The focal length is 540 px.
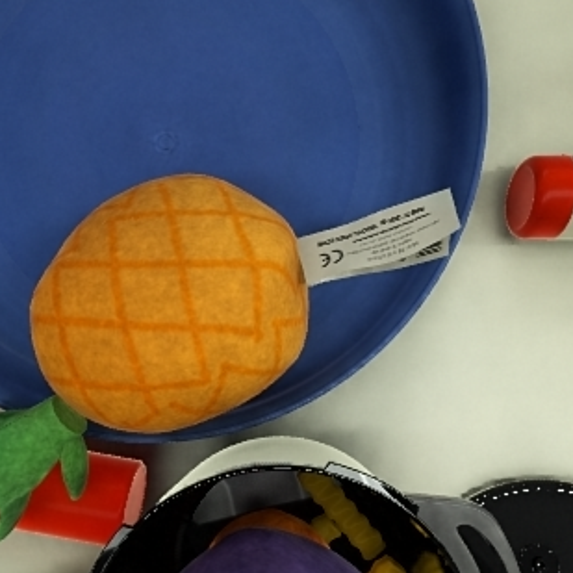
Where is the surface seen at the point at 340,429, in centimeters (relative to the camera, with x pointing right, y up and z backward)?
(2.4, -6.4, -22.9)

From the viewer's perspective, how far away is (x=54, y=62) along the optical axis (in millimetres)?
249

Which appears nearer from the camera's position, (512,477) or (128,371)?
(128,371)

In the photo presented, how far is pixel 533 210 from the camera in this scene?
219 mm

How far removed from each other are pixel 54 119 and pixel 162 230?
11.5cm

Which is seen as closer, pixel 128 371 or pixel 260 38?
pixel 128 371

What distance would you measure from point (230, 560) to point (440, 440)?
6.02 inches

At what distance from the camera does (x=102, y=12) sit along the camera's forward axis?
0.829 ft

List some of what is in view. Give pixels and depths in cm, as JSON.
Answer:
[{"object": "pineapple plushie", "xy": [216, 329], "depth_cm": 15.3}]

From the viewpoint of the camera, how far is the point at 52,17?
252mm

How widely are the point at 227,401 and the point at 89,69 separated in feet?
0.538

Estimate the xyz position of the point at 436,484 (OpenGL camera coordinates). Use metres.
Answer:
(0.067, -0.089, -0.226)

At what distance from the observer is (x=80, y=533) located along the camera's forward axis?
0.188m

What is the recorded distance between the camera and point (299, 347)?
0.180 m

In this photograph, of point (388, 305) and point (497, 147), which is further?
point (497, 147)

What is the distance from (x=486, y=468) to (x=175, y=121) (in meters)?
0.202

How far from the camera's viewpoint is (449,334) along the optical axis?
23.8 centimetres

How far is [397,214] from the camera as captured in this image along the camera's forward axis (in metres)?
0.177
